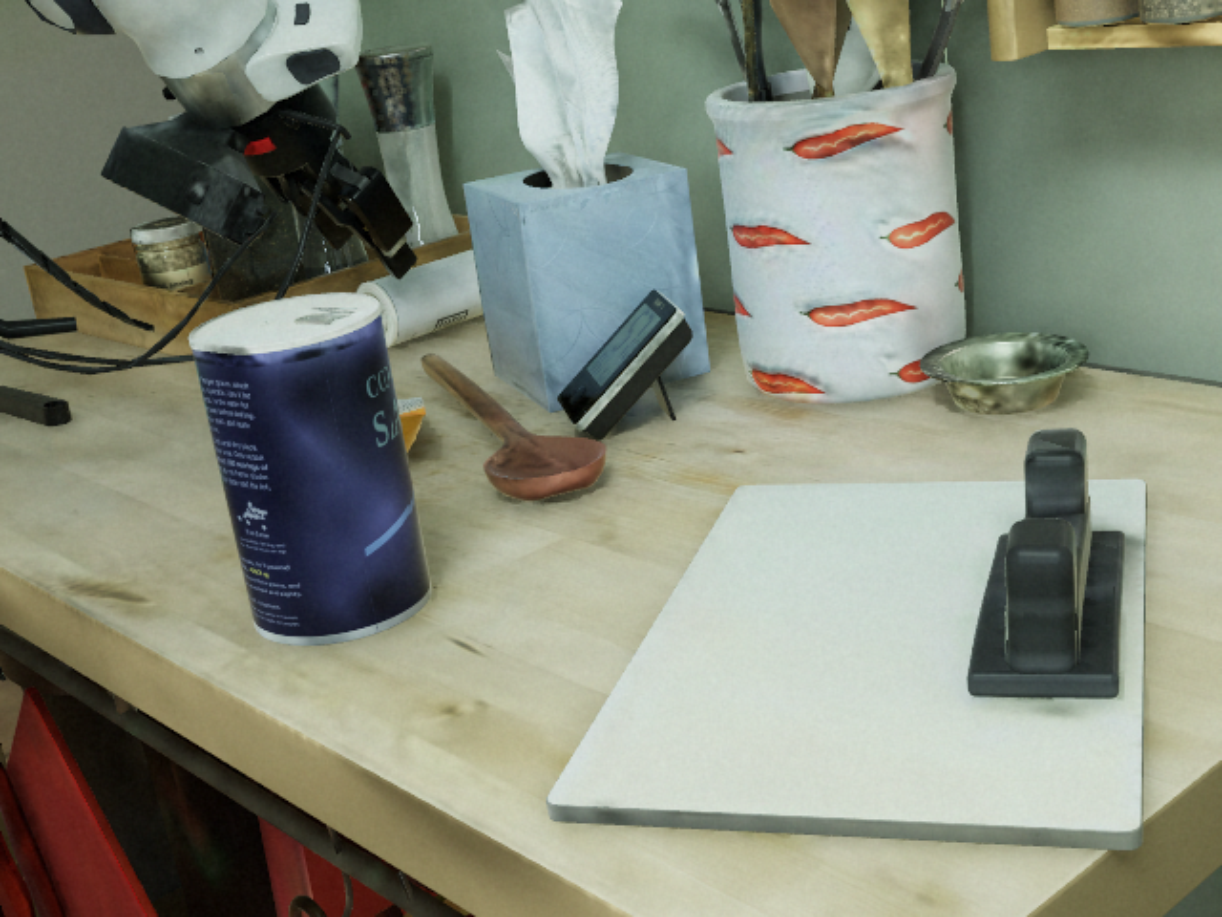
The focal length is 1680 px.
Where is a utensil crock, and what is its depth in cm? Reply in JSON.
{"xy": [858, 331], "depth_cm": 95.0}
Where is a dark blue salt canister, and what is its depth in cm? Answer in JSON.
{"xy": [296, 388], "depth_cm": 71.5}
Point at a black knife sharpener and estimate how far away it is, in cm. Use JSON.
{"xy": [1049, 568], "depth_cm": 59.0}
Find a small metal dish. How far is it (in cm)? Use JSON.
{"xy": [1024, 358], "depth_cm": 96.1}
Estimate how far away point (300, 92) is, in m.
1.07
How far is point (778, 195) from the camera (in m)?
0.94
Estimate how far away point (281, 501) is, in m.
0.73
